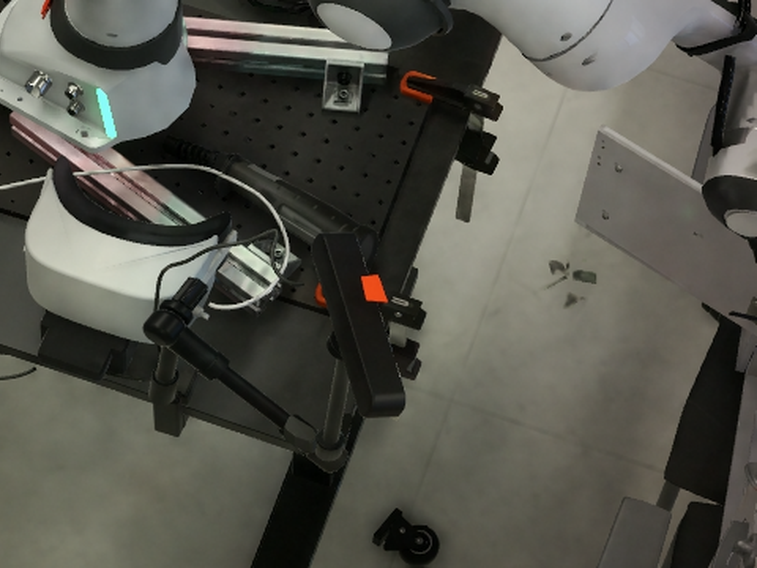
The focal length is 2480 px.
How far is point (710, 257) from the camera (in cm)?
257.9
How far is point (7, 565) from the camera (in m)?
3.14
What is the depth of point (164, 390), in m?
2.37
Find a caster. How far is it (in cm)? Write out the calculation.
Position in the image: (398, 535)
Opposite edges: (381, 523), (436, 556)
Span in the image = √((436 - 381)² + (556 - 523)²) = 64 px
Real span ≈ 8.0 cm
Distance from the camera = focal length × real span / span in the image = 2480 × 8.0 / 64 = 310.0 cm
